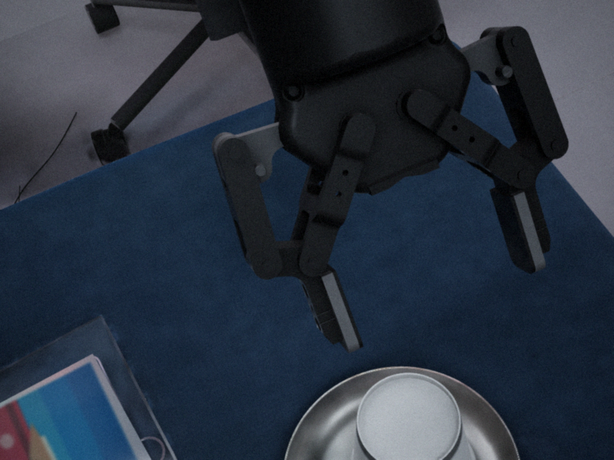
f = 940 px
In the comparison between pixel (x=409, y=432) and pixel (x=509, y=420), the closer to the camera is pixel (x=409, y=432).
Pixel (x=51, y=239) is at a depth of 26.6 inches.
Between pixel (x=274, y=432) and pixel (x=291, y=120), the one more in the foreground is pixel (x=291, y=120).
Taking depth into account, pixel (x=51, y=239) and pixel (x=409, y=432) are 12.6 inches apart.
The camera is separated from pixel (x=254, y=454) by 22.3 inches.
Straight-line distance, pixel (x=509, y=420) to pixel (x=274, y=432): 5.6 inches.
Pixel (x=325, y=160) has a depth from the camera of 14.8 inches.
